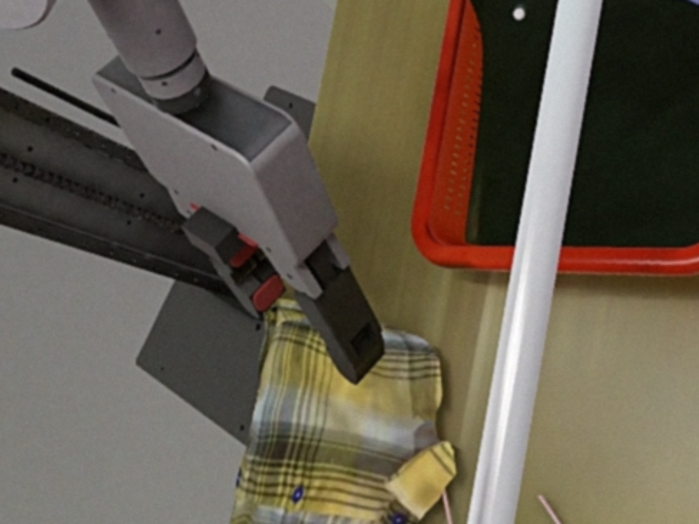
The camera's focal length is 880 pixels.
Prompt: How far do you reckon the red plastic basket located at (439, 245) is from the spot at (609, 2)? Tell me briefly.
Response: Just about 0.235 meters.

Prompt: The drying rack located at (497, 498) is how far from the spot at (381, 378)? Tell me briefly.
Response: Approximately 0.521 meters.

Prompt: Is the red plastic basket located at (439, 245) located more distant from the camera compared to the drying rack located at (497, 498)? Reply YES or NO.
Response: YES.

Prompt: What distance separates the spot at (361, 428) from the spot at (178, 322)? Tell me briefly.
Response: approx 0.718 meters

Prompt: Could you check if the spot at (328, 324) is closer to the camera than 0.3 meters? Reply YES or NO.
Response: NO.

Prompt: Find the distance between the spot at (328, 324) and the spot at (685, 86). Tell me briefly.
Response: They're about 0.337 meters apart.

Prompt: checking depth order, the spot at (178, 322) or the spot at (361, 428) nearer the camera? Tell me briefly.
Response: Closer: the spot at (361, 428)

